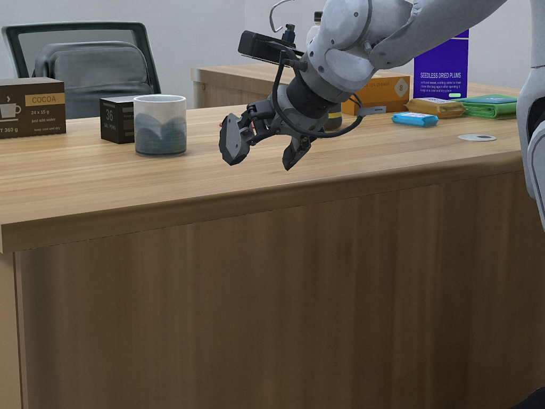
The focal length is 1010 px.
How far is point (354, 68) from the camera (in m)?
1.183
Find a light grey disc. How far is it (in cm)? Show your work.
Location: (480, 137)
Edges: (457, 137), (495, 137)
Span in the image = 495 − 457 = 38 px
Real span ≈ 7.3 cm
Distance = focal length × real span ÷ span in the image = 1010 × 7.3 ÷ 38 = 194.0 cm
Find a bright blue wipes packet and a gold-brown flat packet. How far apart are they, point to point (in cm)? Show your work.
Bright blue wipes packet: pixel (419, 118), depth ≈ 202.7 cm
Gold-brown flat packet: pixel (439, 108), depth ≈ 214.3 cm
Gap in the image plane ≈ 6.7 cm
Depth gap = 214.3 − 202.7 = 11.6 cm
Distance = √(gap in the image plane² + depth gap²) = √(6.7² + 11.6²) = 13.4 cm
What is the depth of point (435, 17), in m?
1.080
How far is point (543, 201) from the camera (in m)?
1.423
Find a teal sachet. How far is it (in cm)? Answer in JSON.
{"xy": [490, 101], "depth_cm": 217.0}
